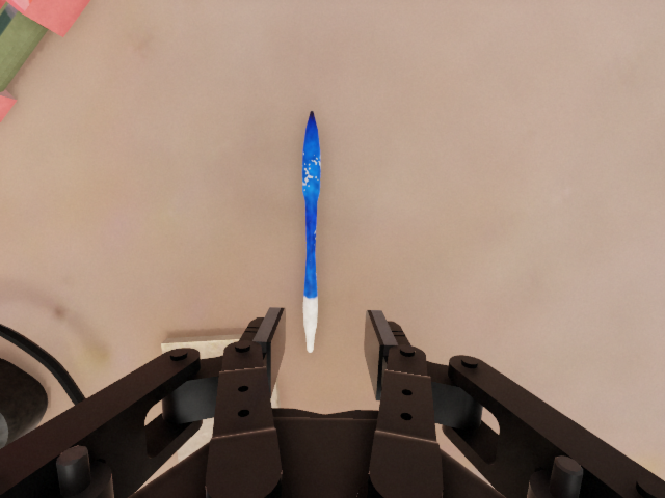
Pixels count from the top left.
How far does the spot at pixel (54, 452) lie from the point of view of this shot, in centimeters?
6.7 centimeters

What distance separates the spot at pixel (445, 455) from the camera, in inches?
2.8 inches

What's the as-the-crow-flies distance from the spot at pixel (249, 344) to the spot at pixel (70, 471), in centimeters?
5.2 centimeters

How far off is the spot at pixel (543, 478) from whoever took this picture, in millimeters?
74 millimeters

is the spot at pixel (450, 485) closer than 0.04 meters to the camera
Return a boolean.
false

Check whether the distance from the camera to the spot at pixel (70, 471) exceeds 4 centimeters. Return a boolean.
true

